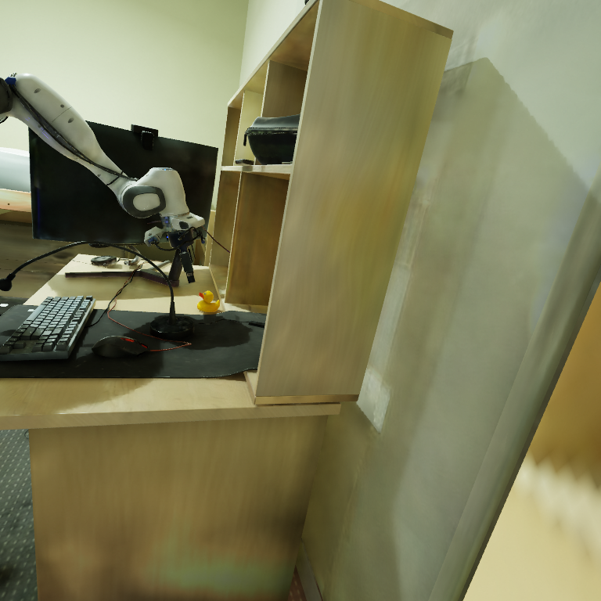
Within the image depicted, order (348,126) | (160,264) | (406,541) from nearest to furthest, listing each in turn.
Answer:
1. (348,126)
2. (406,541)
3. (160,264)

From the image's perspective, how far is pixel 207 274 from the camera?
5.640 ft

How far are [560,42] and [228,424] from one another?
0.858m

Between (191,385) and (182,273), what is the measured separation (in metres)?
0.952

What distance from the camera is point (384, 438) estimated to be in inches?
33.07

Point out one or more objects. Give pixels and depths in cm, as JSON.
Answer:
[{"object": "mouse", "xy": [105, 345], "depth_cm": 84.6}]

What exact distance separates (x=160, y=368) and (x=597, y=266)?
2.677ft

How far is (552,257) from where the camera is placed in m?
0.503

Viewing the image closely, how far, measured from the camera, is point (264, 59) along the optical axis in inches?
37.94

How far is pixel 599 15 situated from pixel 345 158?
1.230ft

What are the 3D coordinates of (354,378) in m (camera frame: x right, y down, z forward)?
(0.124, 0.178, 0.838)

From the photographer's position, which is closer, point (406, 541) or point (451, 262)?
point (451, 262)

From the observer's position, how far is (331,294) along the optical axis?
2.459 ft

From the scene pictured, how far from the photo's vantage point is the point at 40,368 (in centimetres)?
76.2

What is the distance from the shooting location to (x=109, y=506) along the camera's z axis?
0.762 meters

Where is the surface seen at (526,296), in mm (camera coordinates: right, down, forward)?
(329, -5, 535)

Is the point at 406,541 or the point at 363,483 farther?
the point at 363,483

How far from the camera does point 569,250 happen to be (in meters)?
0.481
